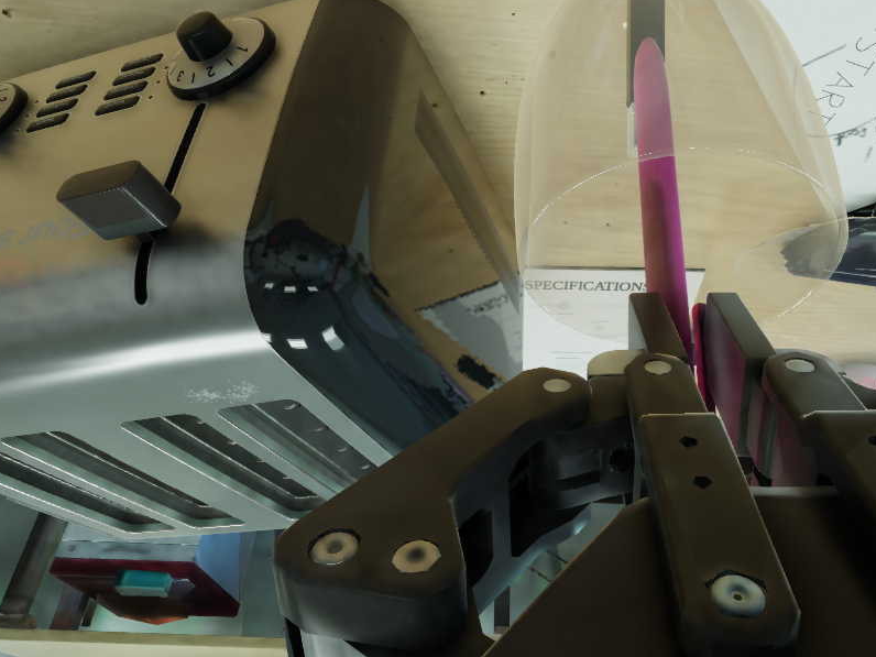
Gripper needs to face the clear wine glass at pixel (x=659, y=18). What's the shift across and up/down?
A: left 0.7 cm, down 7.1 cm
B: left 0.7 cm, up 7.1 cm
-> B
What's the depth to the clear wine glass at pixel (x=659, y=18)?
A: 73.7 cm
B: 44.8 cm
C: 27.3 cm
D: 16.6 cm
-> D
